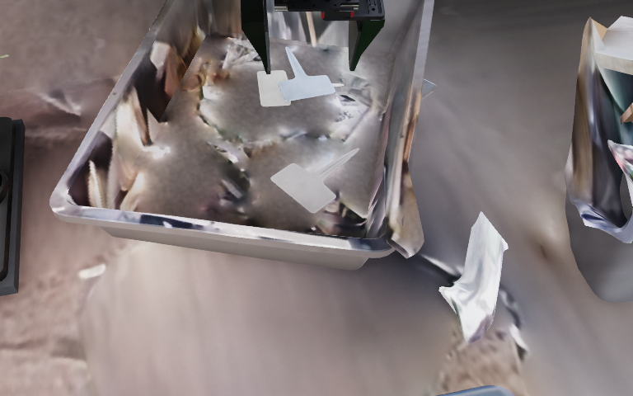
From the camera, how far is the tag at (271,94)? Reply in plain English.
Answer:
That's 668 mm.
Between the spot at (158,167) and the crumpled white wrapper at (475,312), what's closest to the camera? Reply in plain English.
Answer:
That's the crumpled white wrapper at (475,312).
Would the spot at (604,222) be more than 360 mm from the camera in this shot? Reply YES or NO.
Answer:
YES
In this photo, does the spot at (286,185) lie less than 910 mm from the point the shot was taken from? Reply YES or NO.
Answer:
YES
the spot at (192,56) or the spot at (566,175) nearer to camera
Reply in plain English.
Answer:
It's the spot at (566,175).
From where this photo was taken, how far away is the spot at (300,26)? Reply in plain English.
Answer:
724 mm, roughly.
Checking: how far is the spot at (198,140) from my camera right now? Reply in plain English.
Answer:
I'd estimate 614 mm.
What's the as-the-crow-flies distance from the spot at (604,222) to the crumpled white wrapper at (475,312)? Reply in plain English.
Answer:
roughly 128 mm
